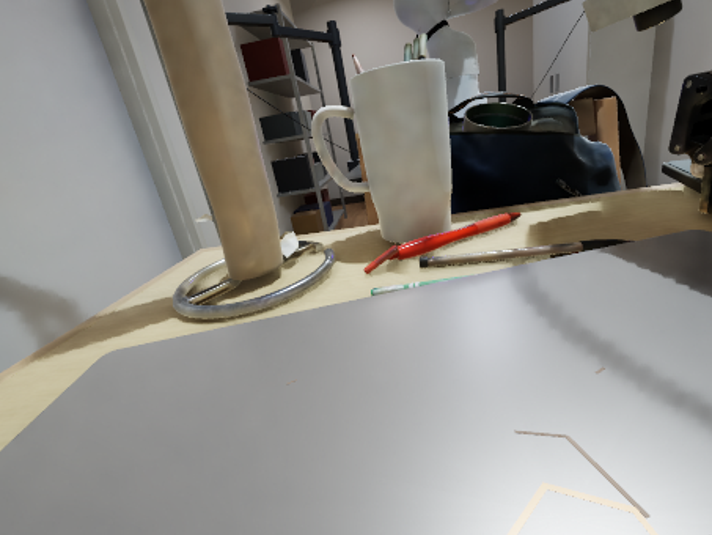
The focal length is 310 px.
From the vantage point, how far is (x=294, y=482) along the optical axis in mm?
93

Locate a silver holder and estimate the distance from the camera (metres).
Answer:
(190, 307), 0.232 metres

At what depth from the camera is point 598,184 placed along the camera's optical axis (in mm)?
357

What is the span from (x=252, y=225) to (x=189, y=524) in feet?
0.610

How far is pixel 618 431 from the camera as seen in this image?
0.084 metres

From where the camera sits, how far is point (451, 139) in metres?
0.370

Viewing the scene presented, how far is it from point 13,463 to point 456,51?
0.866 metres

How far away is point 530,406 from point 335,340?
0.079 m

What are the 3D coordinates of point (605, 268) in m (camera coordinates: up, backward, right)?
(0.001, -0.155, 0.129)

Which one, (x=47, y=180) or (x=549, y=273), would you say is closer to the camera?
(x=549, y=273)

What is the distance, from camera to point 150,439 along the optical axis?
0.385ft

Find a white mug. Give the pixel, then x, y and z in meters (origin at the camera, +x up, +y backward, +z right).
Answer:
[411, 156], at (0.096, -0.252, 0.048)

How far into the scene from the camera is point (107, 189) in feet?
4.070

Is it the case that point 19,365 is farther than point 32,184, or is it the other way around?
point 32,184

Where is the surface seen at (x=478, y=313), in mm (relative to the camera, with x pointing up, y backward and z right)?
(-19, -142, 57)

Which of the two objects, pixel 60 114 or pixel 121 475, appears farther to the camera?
pixel 60 114

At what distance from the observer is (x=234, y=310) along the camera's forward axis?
0.221 m

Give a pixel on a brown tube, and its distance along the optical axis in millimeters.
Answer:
(244, 217), 239 millimeters

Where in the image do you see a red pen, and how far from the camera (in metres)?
[429,243], 0.258 metres

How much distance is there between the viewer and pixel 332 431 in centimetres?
10.4

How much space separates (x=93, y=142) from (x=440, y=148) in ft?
4.768
